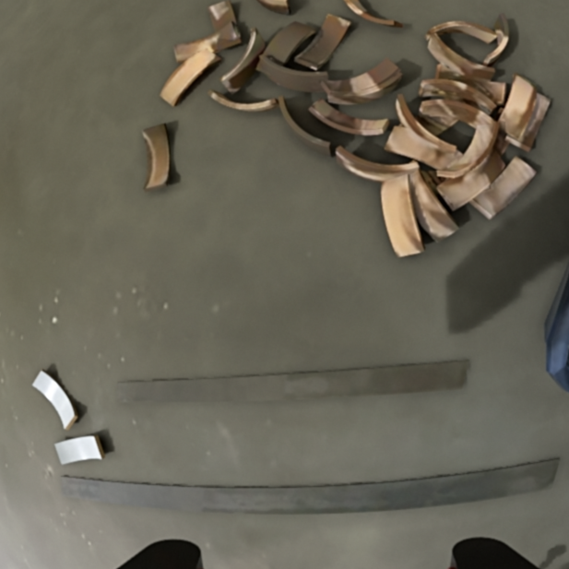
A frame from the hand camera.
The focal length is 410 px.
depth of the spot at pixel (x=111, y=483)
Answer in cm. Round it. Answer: About 35 cm.
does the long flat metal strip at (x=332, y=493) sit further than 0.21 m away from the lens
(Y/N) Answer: Y.
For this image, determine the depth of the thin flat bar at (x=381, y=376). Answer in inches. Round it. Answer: Its depth is about 12 in.
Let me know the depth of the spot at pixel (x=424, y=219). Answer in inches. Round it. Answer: Somewhere near 12 in.
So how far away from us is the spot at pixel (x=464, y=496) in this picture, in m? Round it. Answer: Depth: 0.29 m.
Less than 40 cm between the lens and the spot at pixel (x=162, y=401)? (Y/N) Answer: Y.
